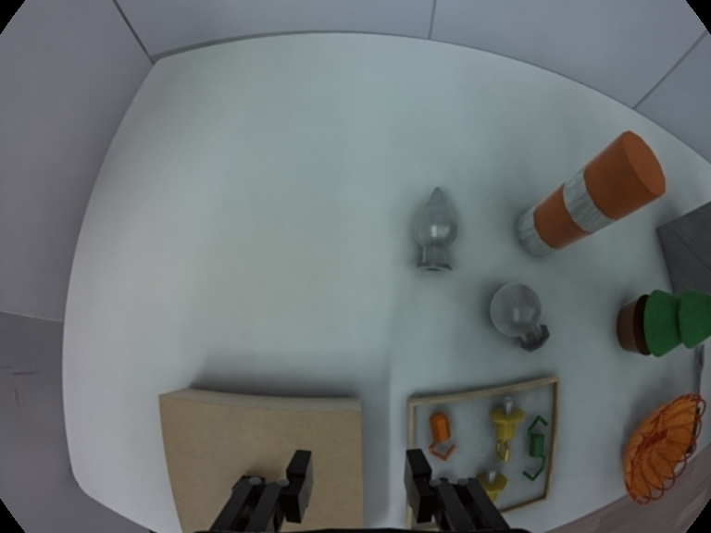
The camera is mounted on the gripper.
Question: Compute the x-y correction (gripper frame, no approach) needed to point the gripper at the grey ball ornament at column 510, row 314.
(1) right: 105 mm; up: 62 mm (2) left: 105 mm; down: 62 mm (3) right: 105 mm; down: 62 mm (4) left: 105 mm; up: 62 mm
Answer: 1

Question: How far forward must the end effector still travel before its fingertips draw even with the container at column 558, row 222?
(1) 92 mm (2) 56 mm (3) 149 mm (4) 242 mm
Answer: 2

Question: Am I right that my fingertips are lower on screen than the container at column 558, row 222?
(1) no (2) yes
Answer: 2

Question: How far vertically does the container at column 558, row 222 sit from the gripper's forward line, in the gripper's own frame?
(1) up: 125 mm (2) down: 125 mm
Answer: 1

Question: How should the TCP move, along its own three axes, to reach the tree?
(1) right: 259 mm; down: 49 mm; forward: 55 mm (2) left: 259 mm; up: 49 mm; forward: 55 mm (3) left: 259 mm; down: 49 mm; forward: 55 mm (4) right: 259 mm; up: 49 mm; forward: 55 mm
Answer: 4

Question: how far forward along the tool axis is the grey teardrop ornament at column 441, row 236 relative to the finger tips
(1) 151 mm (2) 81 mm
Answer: 2

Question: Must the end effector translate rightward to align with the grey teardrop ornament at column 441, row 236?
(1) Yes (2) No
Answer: 1

